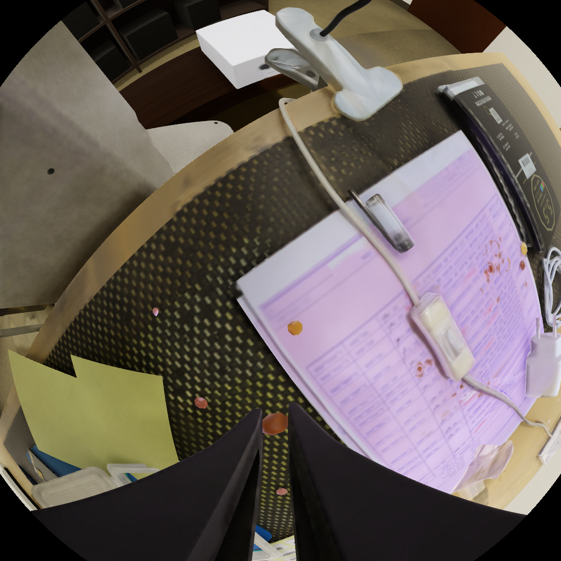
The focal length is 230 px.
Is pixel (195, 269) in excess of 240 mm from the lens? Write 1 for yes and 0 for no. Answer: 0
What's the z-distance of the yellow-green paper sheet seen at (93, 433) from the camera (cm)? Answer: ~11.2 cm
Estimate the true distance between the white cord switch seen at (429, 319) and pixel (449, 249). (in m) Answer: ~0.051 m
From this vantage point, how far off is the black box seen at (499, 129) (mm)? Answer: ~110 mm
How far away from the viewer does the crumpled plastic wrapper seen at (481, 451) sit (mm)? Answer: ~118 mm
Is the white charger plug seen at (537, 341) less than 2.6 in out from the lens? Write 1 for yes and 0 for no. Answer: 0
